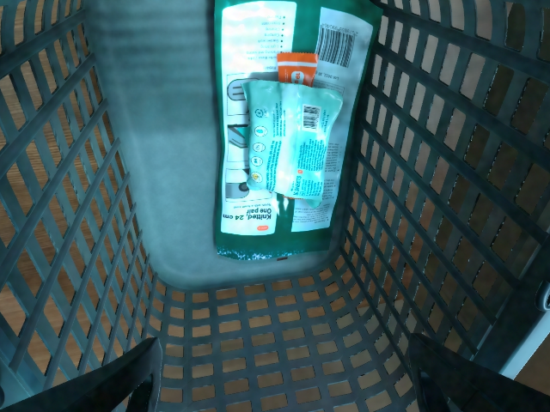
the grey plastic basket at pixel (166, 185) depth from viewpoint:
401 mm.
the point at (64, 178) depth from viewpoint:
404 mm.
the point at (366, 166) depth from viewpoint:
379 mm.
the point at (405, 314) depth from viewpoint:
349 mm.
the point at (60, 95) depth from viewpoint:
238 mm.
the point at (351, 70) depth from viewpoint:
335 mm.
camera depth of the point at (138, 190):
391 mm.
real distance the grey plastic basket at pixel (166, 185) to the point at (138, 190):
27 mm.
